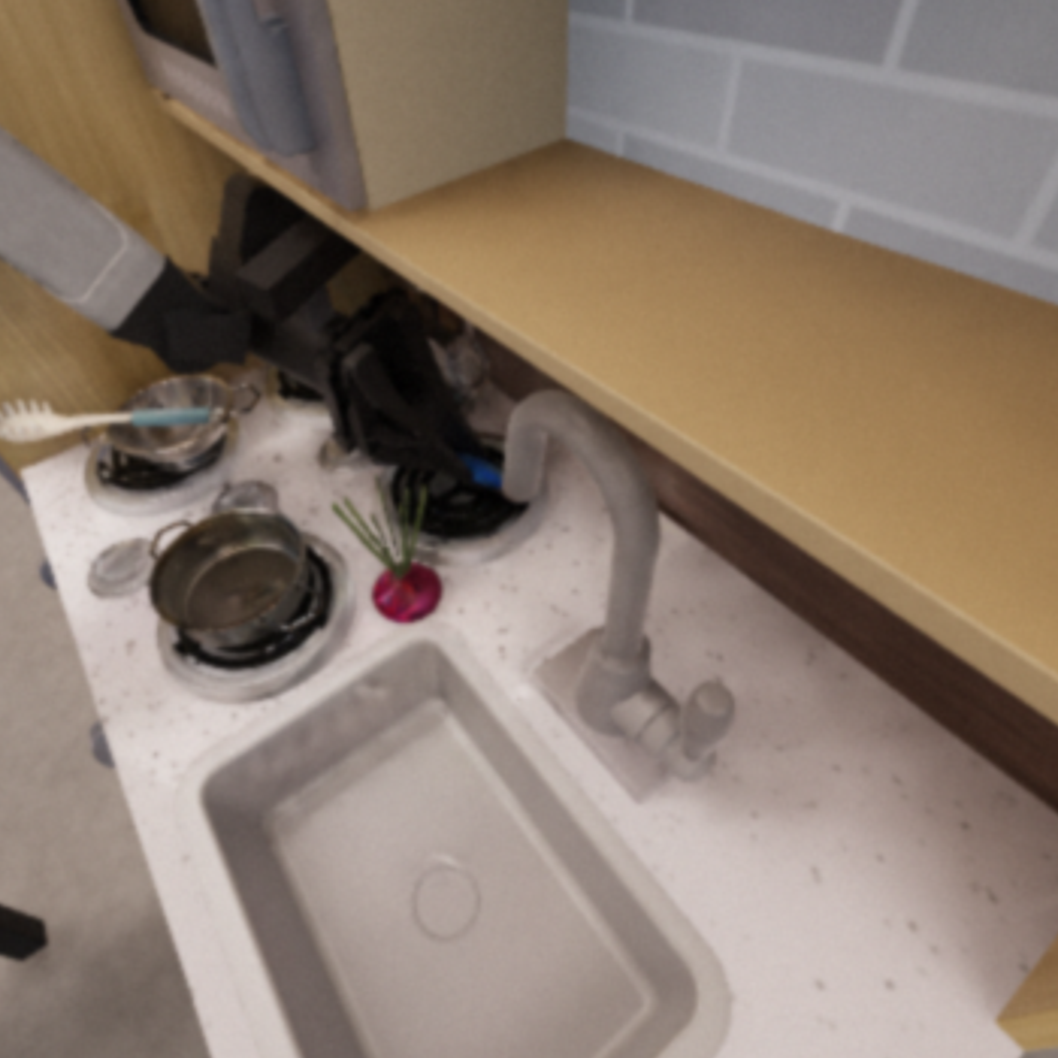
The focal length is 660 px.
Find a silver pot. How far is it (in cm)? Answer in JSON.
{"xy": [255, 590], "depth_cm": 43.6}
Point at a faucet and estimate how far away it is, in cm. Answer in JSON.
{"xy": [618, 457], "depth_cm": 24.4}
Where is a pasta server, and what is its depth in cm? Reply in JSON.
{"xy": [49, 418], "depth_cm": 51.7}
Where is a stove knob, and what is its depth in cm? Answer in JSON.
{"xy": [128, 554], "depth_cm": 47.7}
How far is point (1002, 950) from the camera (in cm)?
28.9
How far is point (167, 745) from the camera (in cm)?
39.0
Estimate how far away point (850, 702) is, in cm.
36.9
